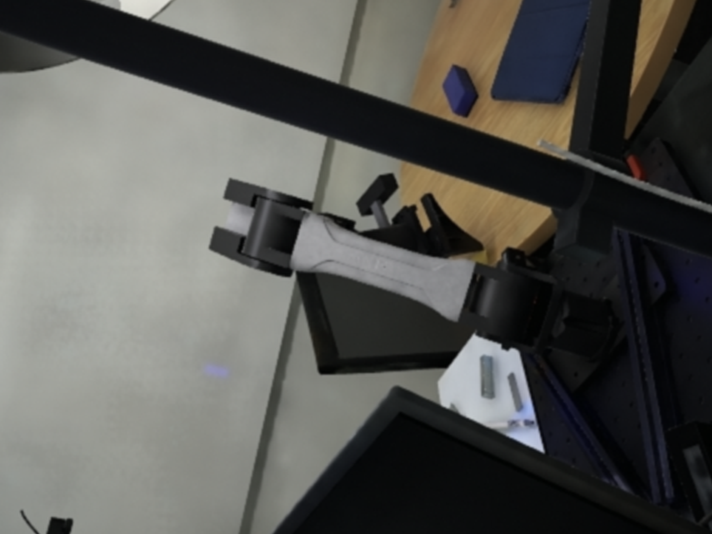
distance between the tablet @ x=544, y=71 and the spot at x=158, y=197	3.0 ft
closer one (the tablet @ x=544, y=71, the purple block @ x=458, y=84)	the tablet
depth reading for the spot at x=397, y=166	6.6 ft
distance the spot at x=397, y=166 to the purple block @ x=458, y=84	1.7 ft
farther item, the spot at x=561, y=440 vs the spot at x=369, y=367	the spot at x=369, y=367
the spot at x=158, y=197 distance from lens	5.9 ft
